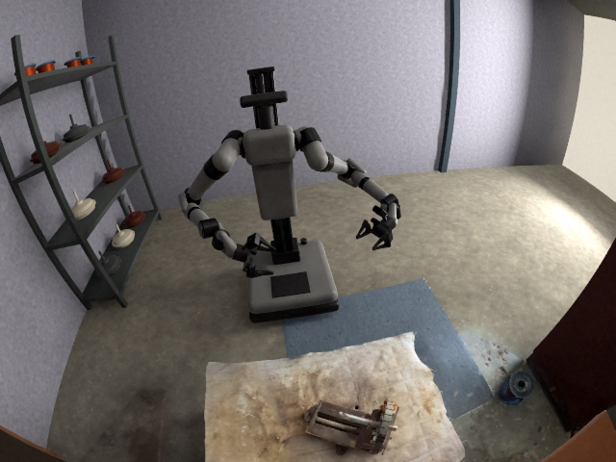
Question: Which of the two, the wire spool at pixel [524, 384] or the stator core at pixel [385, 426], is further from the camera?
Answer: wire spool

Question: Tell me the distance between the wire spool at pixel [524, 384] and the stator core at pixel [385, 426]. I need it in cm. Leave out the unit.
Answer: 95.9

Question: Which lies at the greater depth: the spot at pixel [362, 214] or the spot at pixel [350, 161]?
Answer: spot at pixel [362, 214]

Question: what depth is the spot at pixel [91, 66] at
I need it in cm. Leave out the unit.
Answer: 116.2

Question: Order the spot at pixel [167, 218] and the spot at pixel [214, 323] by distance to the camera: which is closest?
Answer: spot at pixel [214, 323]

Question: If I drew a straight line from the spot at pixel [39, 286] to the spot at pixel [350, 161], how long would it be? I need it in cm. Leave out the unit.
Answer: 196.9

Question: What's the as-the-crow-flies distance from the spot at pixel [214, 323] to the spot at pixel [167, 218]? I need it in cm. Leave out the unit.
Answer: 145.1

